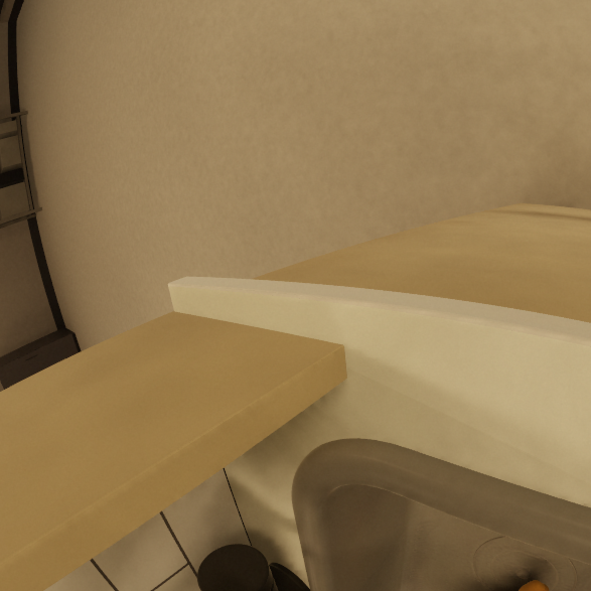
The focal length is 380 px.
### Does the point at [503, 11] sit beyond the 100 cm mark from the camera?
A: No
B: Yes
A

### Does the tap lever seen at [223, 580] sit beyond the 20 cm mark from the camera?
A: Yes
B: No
B

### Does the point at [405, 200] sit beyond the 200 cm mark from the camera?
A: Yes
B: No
B

